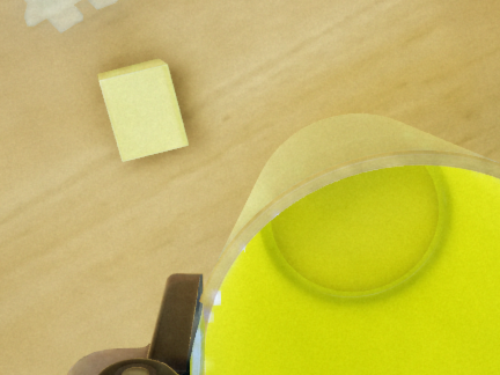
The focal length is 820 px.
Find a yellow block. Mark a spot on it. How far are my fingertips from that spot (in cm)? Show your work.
Where the fingertips would meet: pixel (387, 300), depth ≈ 16.7 cm
Yellow block: pixel (139, 130), depth ≈ 32.3 cm
Ahead = object depth − fingertip depth = 32.3 − 16.7 = 15.6 cm
Right of the fingertips ≈ -6.9 cm
Down from the fingertips ≈ -4.4 cm
Distance = √(ahead² + right² + down²) = √(15.6² + (-6.9)² + (-4.4)²) = 17.6 cm
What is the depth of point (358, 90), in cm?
34.8
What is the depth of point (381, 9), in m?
0.338
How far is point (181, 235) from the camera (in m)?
0.365
